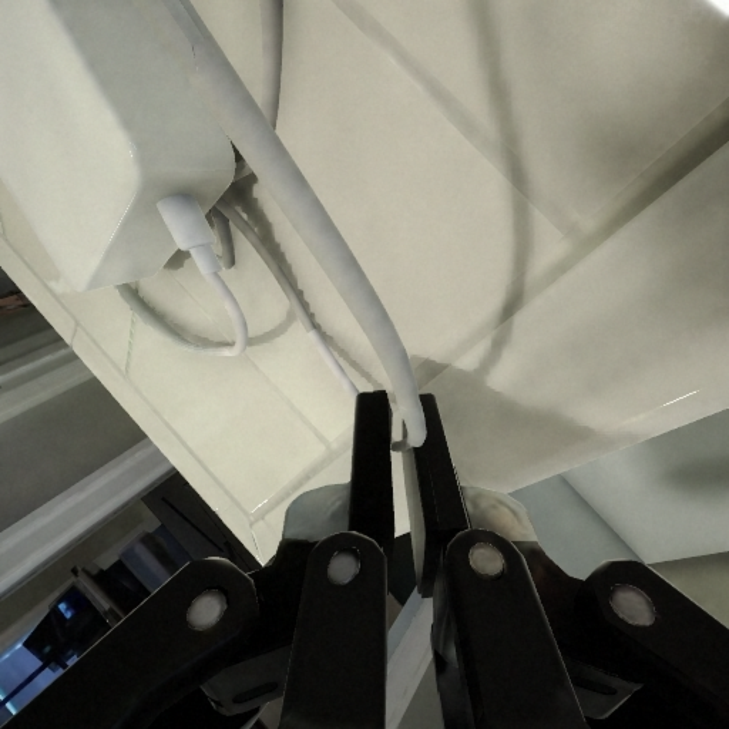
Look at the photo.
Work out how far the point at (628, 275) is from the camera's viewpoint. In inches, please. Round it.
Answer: Around 3 in
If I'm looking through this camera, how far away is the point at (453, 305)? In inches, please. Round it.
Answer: Around 4 in
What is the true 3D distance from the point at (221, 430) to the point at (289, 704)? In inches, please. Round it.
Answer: Around 7 in
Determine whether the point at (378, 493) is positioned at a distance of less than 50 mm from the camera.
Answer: No
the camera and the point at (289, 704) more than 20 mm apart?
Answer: Yes
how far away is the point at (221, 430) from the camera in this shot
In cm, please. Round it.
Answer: Around 21 cm
